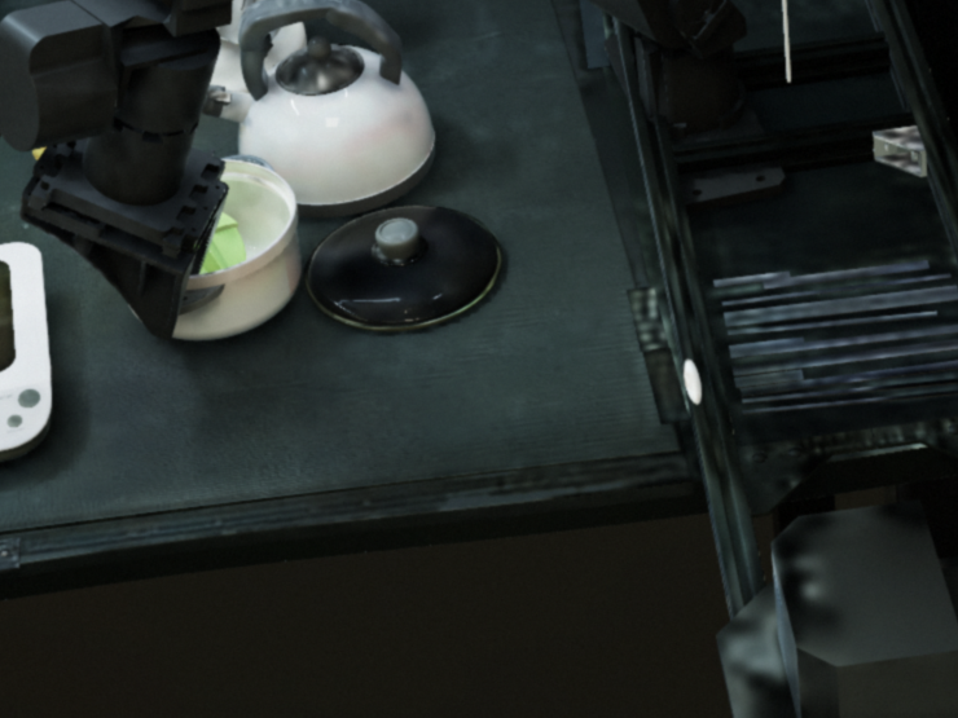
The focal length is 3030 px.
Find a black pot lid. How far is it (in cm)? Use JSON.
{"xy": [416, 251], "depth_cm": 181.8}
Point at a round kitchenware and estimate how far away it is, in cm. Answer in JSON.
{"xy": [341, 167], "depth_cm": 186.5}
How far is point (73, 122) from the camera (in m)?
1.59
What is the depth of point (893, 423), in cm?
166.4
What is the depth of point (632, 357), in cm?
173.7
